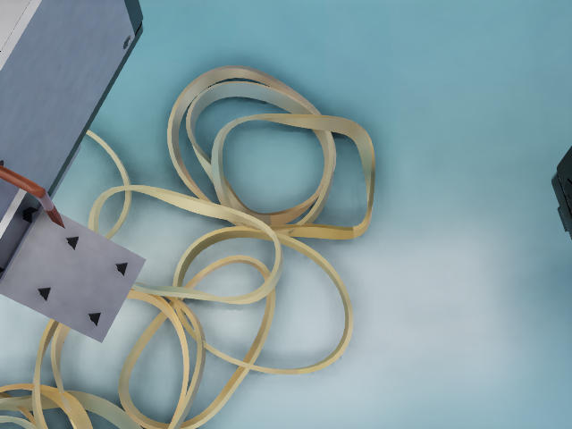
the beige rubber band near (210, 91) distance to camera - 0.414 m
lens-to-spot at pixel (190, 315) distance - 0.395 m
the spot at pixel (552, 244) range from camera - 0.422 m
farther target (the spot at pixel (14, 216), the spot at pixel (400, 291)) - The spot at pixel (400, 291)
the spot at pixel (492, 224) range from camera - 0.422 m
